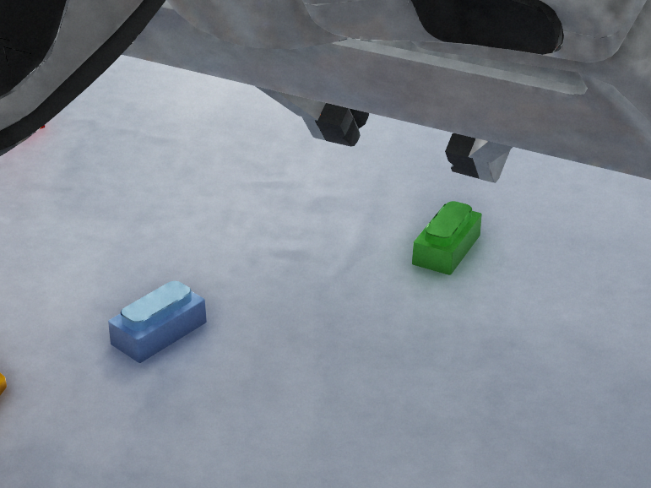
How far off is the green toy brick @ (451, 236) from whoever took this picture (centimetres)? Just the number.
43.6

How far off is the point at (198, 235) from whoever took this picture (centimetres)? Just the number.
46.1

How far off is the point at (24, 100) from whoever took this picture (centimetres)? Just the number.
18.0

How far off is the point at (22, 263) from whoever took this picture (centimetres)? Just the number.
44.4

